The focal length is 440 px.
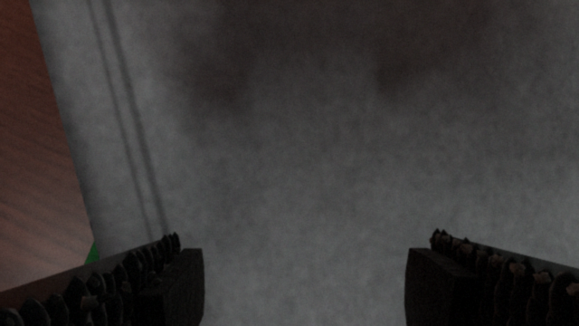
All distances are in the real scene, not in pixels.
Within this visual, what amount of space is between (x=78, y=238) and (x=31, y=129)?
0.193 ft

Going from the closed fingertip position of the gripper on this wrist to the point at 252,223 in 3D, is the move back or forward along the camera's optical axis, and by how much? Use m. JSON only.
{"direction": "forward", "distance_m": 0.047}

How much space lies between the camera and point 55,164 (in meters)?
0.22

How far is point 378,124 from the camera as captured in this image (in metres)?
0.12

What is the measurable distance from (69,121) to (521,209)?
12.9 cm

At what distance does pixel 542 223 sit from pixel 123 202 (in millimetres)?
121

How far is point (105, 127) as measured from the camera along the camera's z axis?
113 millimetres

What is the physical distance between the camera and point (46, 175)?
0.716ft

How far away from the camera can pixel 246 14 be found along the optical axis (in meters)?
0.12

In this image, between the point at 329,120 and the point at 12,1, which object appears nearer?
the point at 329,120

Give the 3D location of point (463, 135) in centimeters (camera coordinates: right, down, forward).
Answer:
(5.0, -0.8, 12.6)

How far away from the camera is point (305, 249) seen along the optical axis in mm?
122

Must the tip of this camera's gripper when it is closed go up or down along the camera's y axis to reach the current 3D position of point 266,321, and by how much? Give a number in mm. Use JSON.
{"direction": "down", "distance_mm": 26}

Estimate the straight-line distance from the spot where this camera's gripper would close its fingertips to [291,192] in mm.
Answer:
49

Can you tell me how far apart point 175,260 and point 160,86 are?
6.4 centimetres

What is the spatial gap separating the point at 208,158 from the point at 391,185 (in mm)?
52

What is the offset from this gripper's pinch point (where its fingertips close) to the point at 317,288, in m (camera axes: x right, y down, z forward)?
(0.005, 0.017, 0.051)

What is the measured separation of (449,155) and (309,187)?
4.2 centimetres

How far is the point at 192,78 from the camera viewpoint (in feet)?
0.38

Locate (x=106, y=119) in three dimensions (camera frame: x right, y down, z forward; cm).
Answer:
(-4.8, -1.1, 11.3)

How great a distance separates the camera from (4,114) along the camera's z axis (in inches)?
8.41

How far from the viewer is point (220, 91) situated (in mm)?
116

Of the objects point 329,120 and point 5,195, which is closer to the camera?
point 329,120

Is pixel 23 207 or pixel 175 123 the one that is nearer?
pixel 175 123

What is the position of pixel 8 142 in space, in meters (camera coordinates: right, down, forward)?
(-0.139, -0.010, 0.215)
